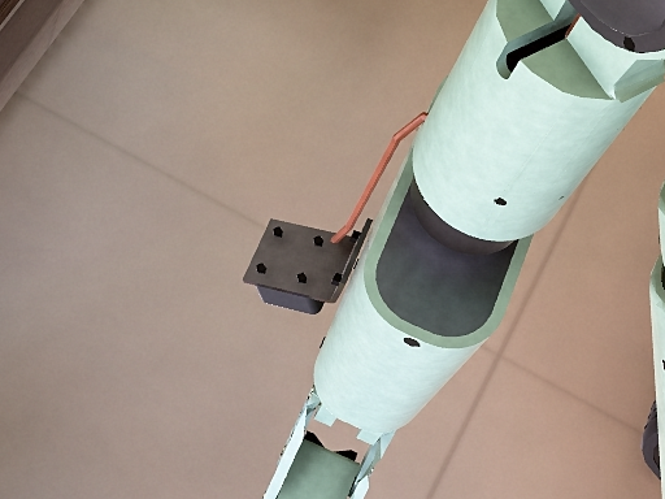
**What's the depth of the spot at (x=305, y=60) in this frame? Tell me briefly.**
Roughly 50.3 in.

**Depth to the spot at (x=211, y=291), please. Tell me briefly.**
About 45.8 in from the camera.

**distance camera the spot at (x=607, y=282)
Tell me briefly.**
Depth: 48.7 in.

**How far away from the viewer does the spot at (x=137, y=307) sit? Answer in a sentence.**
It's 45.1 in away.

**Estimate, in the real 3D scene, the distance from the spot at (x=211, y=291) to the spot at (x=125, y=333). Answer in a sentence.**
That's roughly 3.0 in.

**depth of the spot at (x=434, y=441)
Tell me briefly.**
45.0 in, roughly.

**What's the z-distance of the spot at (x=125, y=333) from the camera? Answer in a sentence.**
The camera is 44.7 in from the spot at (x=125, y=333).

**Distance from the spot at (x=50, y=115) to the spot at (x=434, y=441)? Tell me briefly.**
About 16.2 in.

